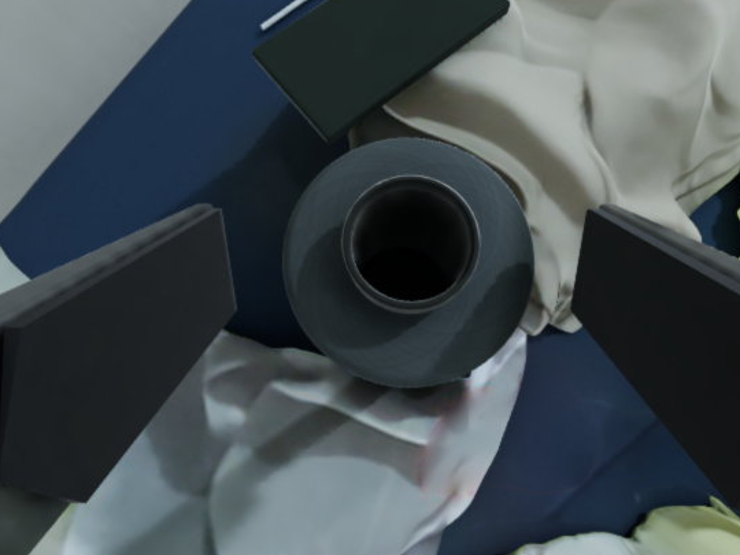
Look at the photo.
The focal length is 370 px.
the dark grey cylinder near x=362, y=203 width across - 69 mm
